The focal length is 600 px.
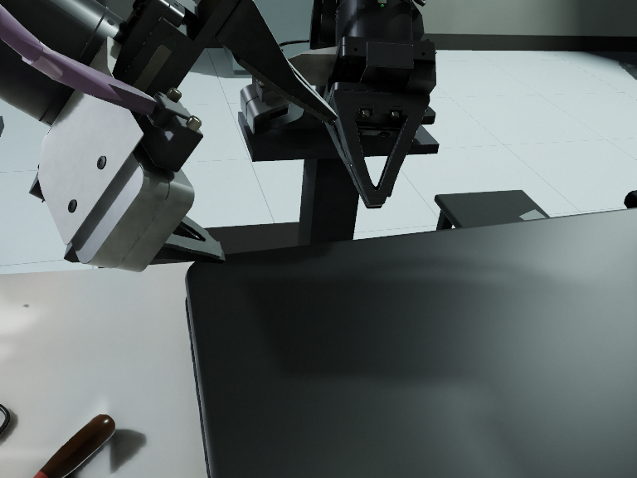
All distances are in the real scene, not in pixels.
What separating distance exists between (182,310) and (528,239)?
24.7cm

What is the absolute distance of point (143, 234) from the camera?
209 millimetres

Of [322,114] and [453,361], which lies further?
[453,361]

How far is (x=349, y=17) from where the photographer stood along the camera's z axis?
429 mm

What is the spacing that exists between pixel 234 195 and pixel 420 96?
1.696m

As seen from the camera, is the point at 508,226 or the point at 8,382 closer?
the point at 8,382

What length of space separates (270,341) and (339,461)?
0.079 meters

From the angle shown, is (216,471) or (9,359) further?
(9,359)

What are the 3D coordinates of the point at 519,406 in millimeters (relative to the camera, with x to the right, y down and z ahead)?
(102, 85, 305)

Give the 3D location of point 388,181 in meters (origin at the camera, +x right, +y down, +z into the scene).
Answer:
(0.049, -0.041, 0.422)

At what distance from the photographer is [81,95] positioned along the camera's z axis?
0.743 ft

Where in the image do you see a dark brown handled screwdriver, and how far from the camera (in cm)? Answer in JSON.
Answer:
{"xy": [100, 425], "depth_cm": 32.2}

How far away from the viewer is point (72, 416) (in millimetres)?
342

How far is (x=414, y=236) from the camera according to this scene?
0.410 m

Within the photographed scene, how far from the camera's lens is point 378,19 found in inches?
16.55

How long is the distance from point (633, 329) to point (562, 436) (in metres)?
0.101

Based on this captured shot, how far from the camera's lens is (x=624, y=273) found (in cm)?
39.4

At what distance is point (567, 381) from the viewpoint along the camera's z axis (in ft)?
1.049
